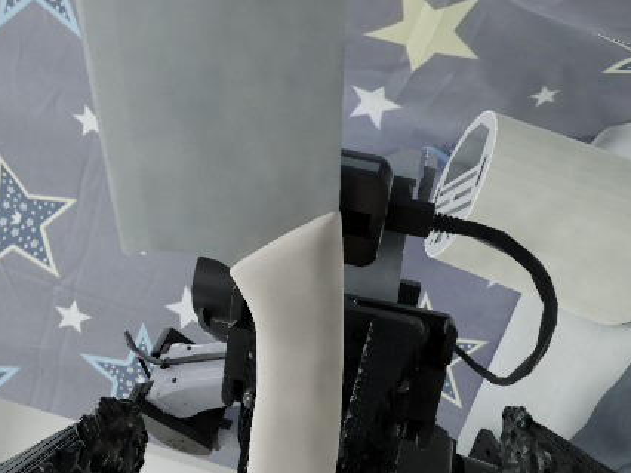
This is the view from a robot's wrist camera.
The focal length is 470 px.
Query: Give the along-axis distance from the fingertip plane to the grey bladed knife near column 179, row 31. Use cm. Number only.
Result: 2.2
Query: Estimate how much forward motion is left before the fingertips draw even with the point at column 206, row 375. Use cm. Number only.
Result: 25.8
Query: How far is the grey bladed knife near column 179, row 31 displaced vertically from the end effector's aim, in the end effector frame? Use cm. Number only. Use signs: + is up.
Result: 7.4
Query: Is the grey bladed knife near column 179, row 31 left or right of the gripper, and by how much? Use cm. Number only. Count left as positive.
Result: 2.5
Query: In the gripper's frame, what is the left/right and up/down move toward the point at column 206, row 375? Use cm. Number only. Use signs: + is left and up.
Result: 10.9, -18.7
